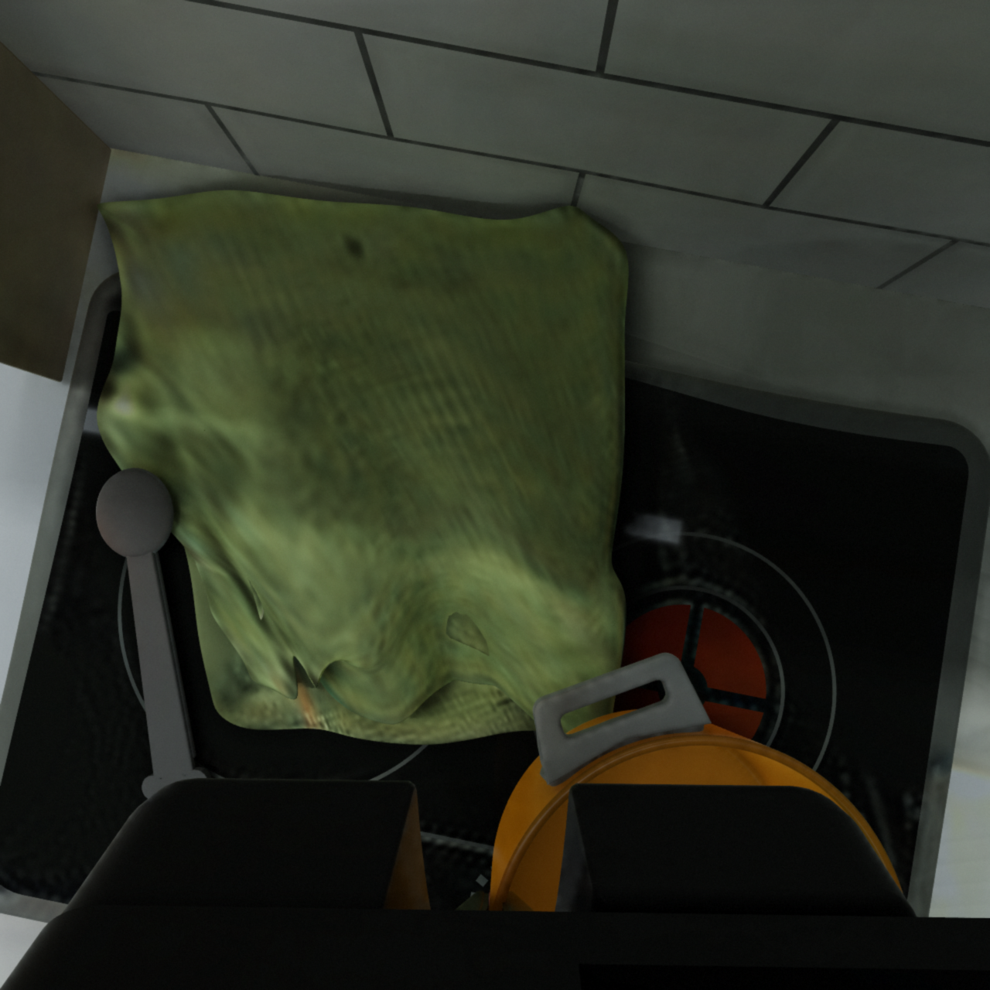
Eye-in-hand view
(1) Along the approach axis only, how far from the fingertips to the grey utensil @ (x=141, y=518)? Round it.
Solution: 3 inches.
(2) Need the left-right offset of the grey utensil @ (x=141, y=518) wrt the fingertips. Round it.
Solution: 4 inches to the left.
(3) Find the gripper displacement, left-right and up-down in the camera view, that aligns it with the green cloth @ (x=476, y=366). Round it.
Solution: 0 inches to the left, 4 inches up.
